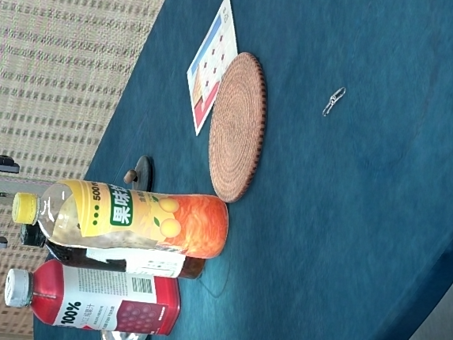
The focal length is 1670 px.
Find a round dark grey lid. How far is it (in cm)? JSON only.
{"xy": [141, 176], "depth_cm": 199.7}
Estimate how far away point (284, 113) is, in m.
1.611
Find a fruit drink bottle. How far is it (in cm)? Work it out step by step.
Position in the image: (104, 225)
Endpoints: (35, 209), (227, 229)
Span in pixels = √((227 - 35)² + (229 - 209)²) = 193 px
Actual span ≈ 19.7 cm
Distance from the camera = focal length × actual span / span in pixels = 1670 × 19.7 / 193 = 170.5 cm
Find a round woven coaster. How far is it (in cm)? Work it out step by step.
Position in the image: (233, 179)
Endpoints: (228, 202), (247, 52)
Span in pixels = √((247 - 228)² + (202 - 52)²) = 151 px
Actual span ≈ 15.5 cm
Distance from the camera = focal length × actual span / span in pixels = 1670 × 15.5 / 151 = 171.4 cm
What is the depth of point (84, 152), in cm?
242.1
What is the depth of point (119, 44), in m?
2.337
